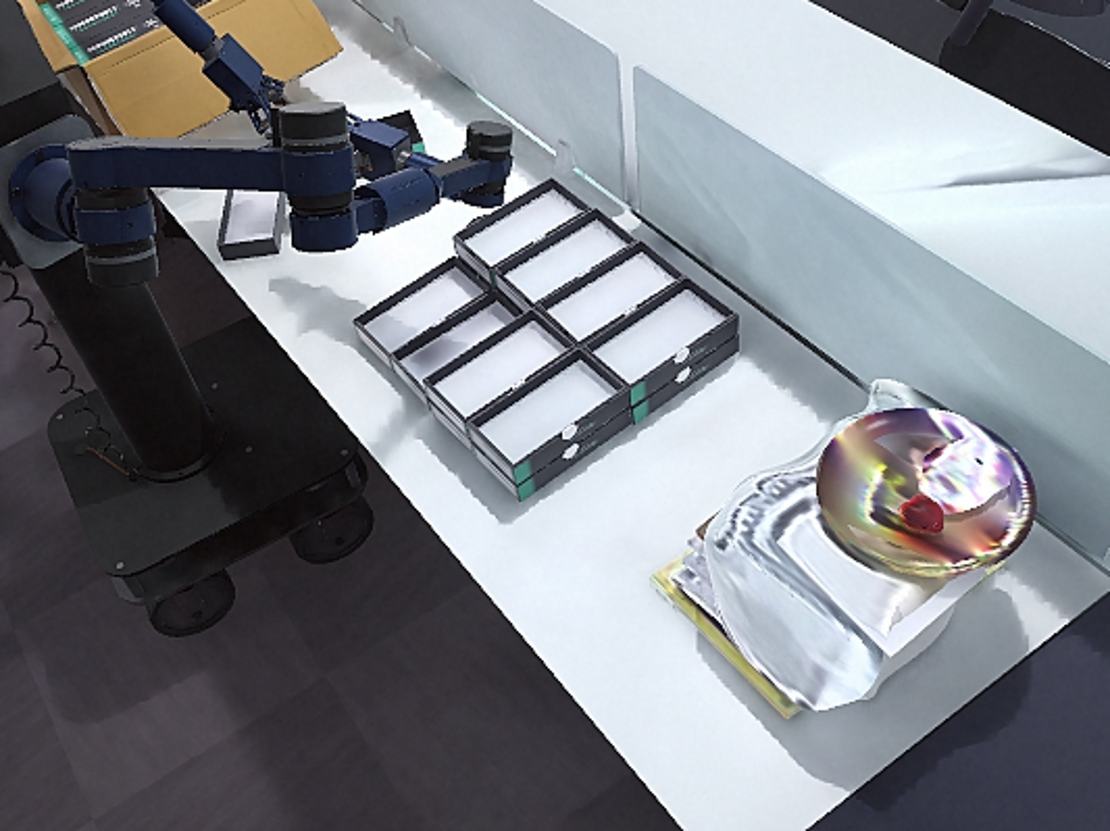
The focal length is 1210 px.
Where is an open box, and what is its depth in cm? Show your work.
Position in the image: (400, 309)
Opposite edges: (370, 348), (468, 267)
Size in the image = sqrt((468 - 370)^2 + (348 - 267)^2) = 127 px
True size: about 20.8 cm
Depth = focal length * true size / size in the image = 1210 * 20.8 / 127 = 198.2 cm
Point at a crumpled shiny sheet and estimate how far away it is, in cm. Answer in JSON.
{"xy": [871, 625], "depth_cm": 127.5}
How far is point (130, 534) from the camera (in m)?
2.213
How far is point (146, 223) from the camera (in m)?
1.449
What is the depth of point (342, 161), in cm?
130.8
